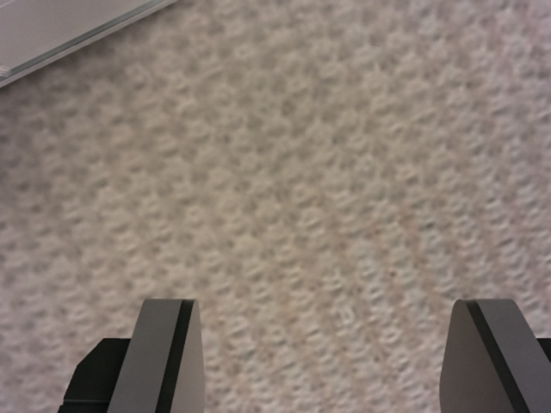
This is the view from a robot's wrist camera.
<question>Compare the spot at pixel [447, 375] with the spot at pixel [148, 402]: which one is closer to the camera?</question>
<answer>spot at pixel [148, 402]</answer>
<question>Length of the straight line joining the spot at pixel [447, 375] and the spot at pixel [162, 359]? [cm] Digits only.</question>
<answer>4.2</answer>
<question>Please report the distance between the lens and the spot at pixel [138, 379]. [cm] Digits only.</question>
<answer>6.9</answer>
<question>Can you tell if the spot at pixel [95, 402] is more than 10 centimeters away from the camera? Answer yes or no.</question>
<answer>No.</answer>
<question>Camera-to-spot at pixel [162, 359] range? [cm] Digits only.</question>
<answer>7.1</answer>
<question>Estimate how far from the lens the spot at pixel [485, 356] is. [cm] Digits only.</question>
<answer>7.3</answer>
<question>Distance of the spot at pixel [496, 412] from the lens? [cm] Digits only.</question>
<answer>7.0</answer>
